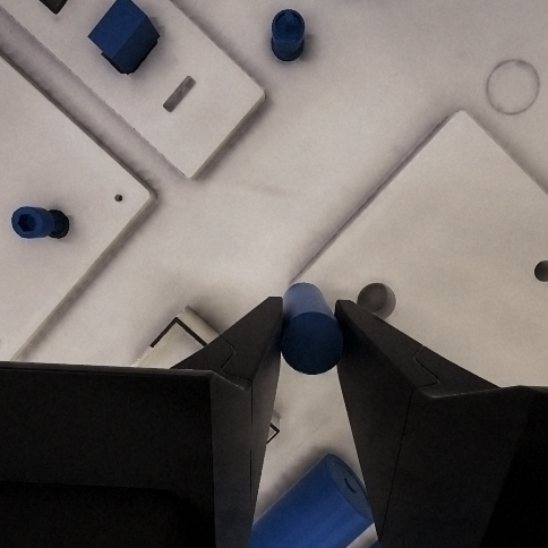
Which is the far one, the blue peg at (323, 344) or point (153, 280)?
=> Point (153, 280) is the farther one.
Please report the distance between the lens and the large blue cylinder at (285, 544).
=> That's 16.0 cm.
For this image, determine the depth of point (7, 49).
=> Close to 16.4 cm.
Point (292, 121) is how far from the camera?
=> Around 16.5 cm.
